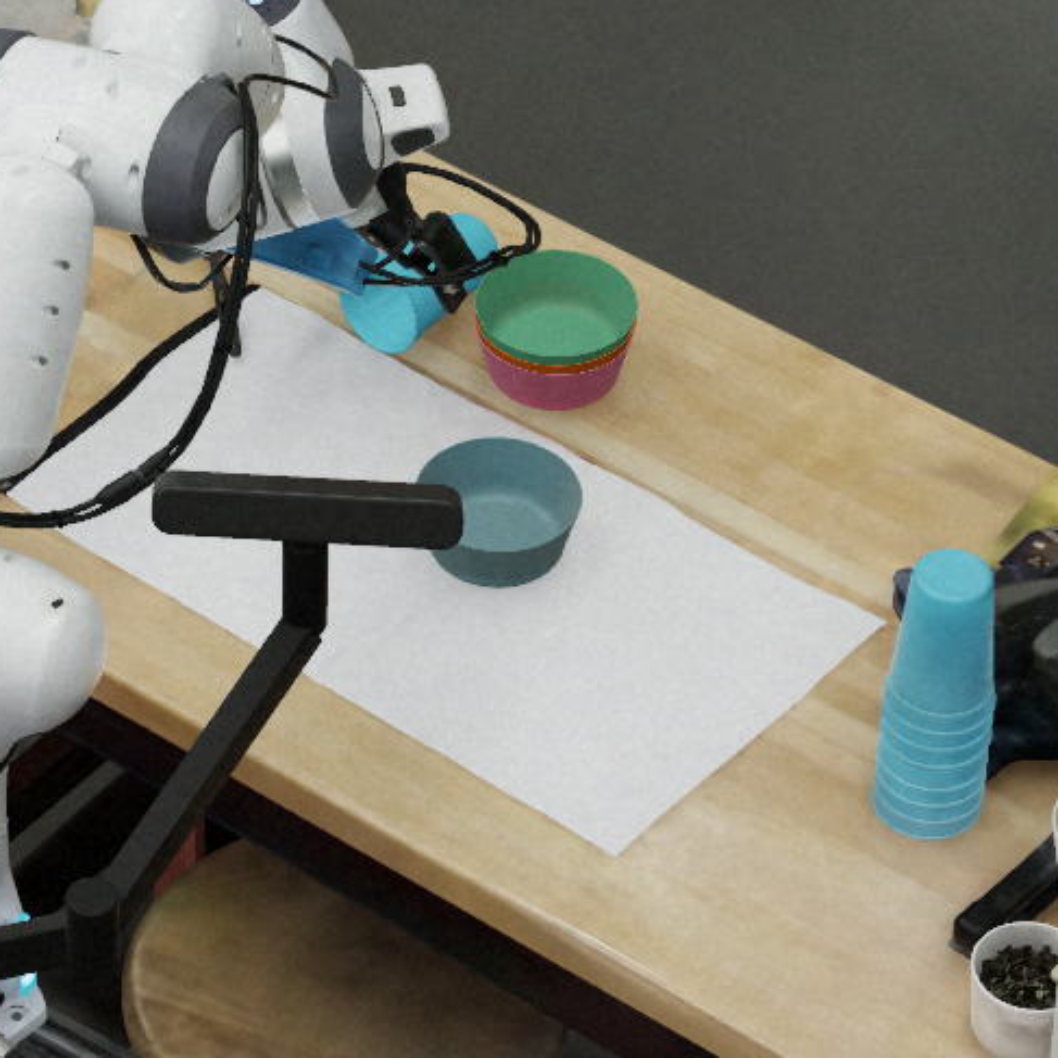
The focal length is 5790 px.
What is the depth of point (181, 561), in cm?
417.4
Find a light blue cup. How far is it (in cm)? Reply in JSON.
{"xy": [933, 648], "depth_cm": 385.1}
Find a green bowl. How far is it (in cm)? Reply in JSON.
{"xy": [578, 294], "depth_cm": 433.7}
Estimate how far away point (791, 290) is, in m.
5.897
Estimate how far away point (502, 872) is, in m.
3.944
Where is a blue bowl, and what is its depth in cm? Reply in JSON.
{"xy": [505, 544], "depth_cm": 417.4}
